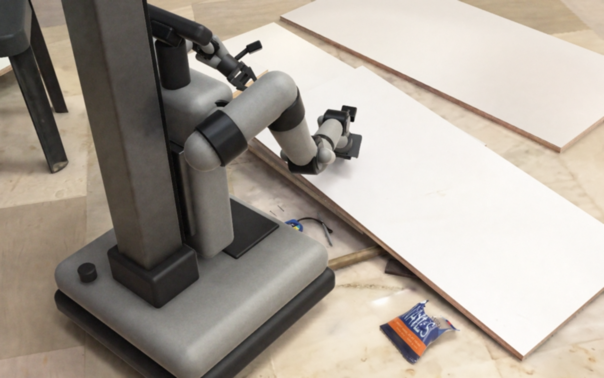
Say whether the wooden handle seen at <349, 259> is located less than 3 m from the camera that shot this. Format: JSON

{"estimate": true}

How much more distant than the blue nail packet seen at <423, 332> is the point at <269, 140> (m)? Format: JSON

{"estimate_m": 0.49}

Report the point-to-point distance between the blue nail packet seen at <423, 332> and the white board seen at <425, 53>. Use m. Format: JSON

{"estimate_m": 1.38}

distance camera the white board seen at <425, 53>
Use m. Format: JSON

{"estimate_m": 2.93}

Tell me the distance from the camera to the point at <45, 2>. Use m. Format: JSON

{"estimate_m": 3.43}

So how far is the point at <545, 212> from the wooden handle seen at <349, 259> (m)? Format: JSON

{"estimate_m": 0.55}

